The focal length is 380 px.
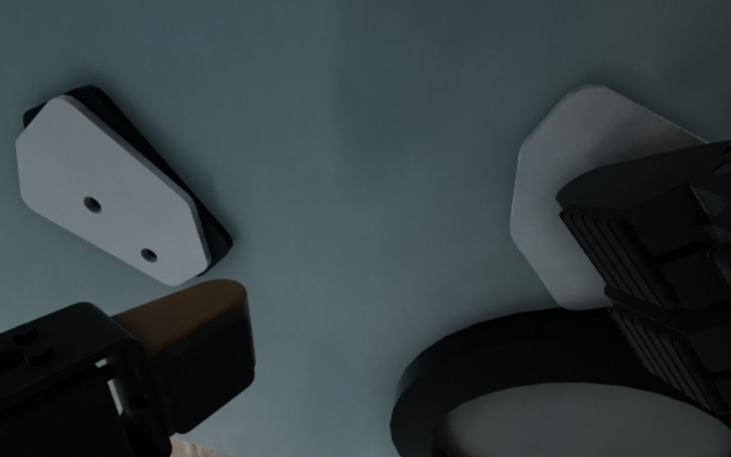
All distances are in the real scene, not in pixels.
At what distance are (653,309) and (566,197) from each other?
0.102ft

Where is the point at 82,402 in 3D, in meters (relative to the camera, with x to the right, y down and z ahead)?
(-0.049, 0.030, 0.062)

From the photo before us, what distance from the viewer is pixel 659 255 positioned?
0.230 feet

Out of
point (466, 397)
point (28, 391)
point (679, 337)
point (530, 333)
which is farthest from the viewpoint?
point (466, 397)

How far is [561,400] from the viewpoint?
5.57 inches

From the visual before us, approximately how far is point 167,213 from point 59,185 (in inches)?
1.54

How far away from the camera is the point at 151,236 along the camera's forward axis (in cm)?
13.0

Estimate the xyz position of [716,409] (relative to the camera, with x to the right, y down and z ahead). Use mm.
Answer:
(72, 37, 79)

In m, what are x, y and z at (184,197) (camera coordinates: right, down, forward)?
(-0.057, -0.009, 0.118)

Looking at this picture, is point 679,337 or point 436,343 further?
point 436,343

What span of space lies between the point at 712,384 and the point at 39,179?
0.192 m

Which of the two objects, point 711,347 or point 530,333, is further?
point 530,333

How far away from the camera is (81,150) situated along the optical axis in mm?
114

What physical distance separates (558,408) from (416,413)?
0.176ft

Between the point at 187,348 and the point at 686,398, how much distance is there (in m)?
0.141

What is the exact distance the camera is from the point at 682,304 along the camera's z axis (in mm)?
70

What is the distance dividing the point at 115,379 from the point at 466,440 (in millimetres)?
148

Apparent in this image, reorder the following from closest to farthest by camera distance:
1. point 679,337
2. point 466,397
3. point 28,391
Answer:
point 28,391, point 679,337, point 466,397

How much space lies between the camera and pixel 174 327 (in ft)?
0.258

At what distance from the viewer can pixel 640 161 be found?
0.076 metres

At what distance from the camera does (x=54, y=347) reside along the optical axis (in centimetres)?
6.4

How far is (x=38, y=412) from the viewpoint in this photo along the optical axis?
0.057 m

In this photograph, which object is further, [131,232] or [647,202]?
[131,232]
